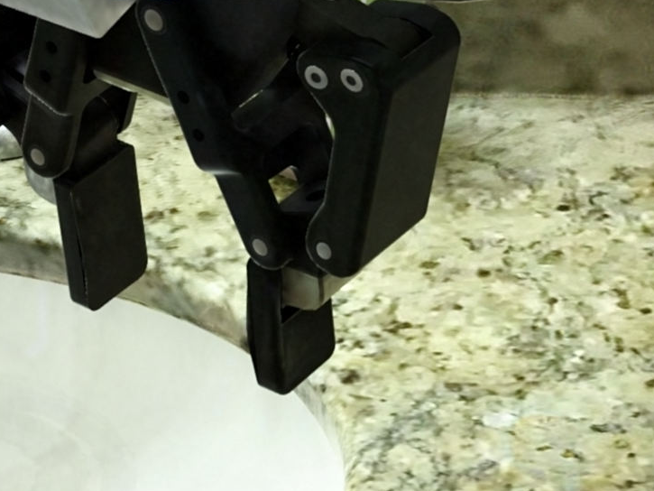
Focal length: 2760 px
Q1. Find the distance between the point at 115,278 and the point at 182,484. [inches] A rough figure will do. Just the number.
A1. 15

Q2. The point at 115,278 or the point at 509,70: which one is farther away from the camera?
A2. point at 509,70

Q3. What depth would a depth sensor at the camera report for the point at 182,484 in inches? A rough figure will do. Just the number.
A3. 41

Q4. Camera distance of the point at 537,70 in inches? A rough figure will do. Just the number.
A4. 44

